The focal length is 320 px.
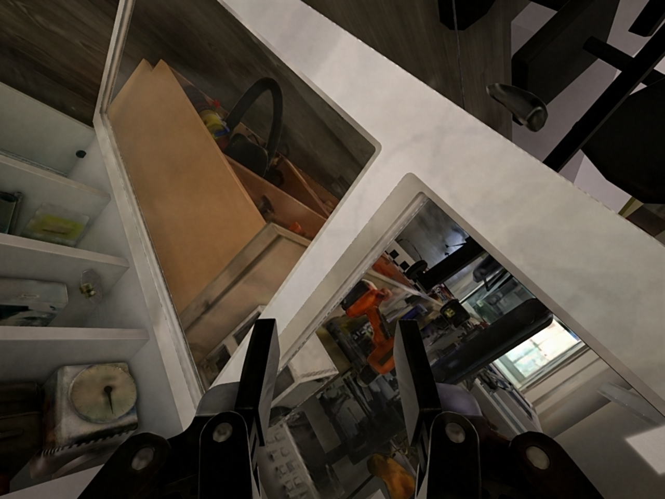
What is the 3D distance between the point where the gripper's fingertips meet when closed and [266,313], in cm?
25.9

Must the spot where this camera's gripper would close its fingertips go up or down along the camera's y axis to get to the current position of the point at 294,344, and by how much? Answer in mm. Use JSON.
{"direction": "down", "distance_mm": 69}

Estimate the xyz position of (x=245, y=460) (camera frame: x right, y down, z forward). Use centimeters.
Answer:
(-2.1, 5.1, 7.8)

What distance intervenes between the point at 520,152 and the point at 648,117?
1.346m

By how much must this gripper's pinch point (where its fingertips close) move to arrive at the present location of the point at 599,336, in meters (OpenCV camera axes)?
(0.144, 0.014, 0.044)

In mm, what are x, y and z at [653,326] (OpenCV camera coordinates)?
(162, 39, 160)

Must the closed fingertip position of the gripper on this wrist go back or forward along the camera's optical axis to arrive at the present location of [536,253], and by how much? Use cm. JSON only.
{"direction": "forward", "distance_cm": 6.5}

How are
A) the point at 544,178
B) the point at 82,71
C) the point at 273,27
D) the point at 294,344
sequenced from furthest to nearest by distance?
the point at 82,71, the point at 273,27, the point at 294,344, the point at 544,178

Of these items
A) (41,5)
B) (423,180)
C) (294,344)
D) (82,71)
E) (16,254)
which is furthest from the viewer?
(82,71)

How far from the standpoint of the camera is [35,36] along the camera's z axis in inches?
34.68

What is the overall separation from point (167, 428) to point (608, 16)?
1.948 m

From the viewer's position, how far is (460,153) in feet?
0.746

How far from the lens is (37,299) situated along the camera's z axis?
0.612 metres

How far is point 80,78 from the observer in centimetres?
99.6

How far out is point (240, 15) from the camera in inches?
17.01

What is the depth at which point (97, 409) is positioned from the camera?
546mm

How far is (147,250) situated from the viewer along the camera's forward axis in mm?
652

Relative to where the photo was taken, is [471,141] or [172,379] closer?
[471,141]

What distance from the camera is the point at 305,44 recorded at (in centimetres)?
34.1

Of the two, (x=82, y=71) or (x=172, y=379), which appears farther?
(x=82, y=71)

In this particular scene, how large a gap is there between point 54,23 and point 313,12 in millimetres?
1005

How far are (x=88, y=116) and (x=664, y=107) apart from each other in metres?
1.936

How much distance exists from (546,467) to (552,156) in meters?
0.470

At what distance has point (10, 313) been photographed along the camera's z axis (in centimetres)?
60.2

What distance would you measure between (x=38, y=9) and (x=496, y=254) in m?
1.275

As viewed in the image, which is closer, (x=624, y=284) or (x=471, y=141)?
(x=624, y=284)

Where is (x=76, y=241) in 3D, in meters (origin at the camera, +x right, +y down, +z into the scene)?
(-0.716, -0.021, 0.890)
